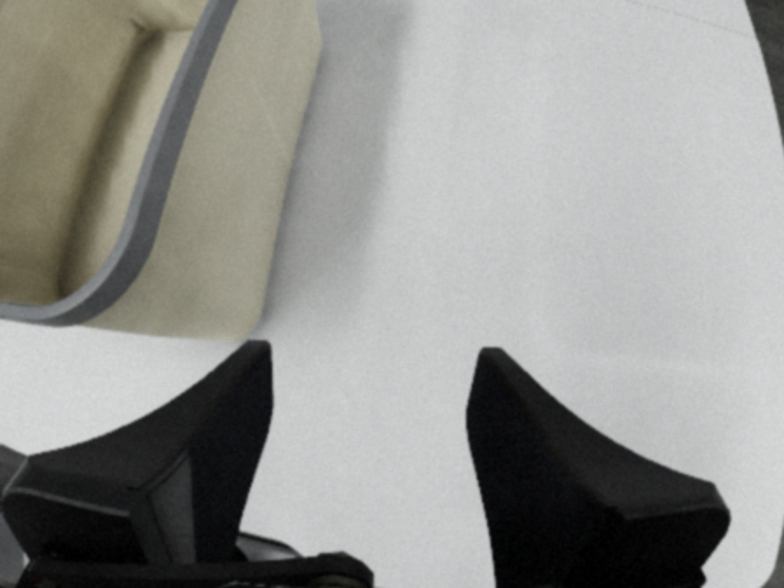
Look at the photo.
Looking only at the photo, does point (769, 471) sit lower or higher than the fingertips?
lower
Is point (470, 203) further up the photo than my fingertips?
yes
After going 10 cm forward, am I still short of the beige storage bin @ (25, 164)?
yes
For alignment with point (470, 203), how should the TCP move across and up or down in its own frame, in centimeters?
7.3 to the right, 3.5 down
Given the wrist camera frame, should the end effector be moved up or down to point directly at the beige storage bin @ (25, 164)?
up
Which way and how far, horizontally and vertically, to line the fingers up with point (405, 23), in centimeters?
2.4 to the right, 12.1 up
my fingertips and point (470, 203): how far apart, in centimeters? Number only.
30.7
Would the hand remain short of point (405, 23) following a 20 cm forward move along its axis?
yes
